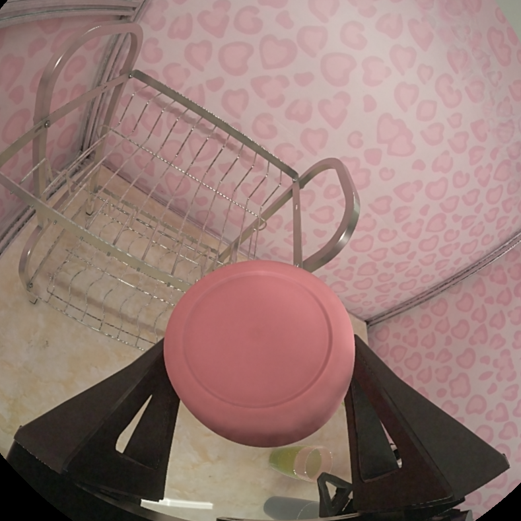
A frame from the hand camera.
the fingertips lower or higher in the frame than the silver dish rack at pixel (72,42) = lower
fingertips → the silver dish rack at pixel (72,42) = 25 centimeters
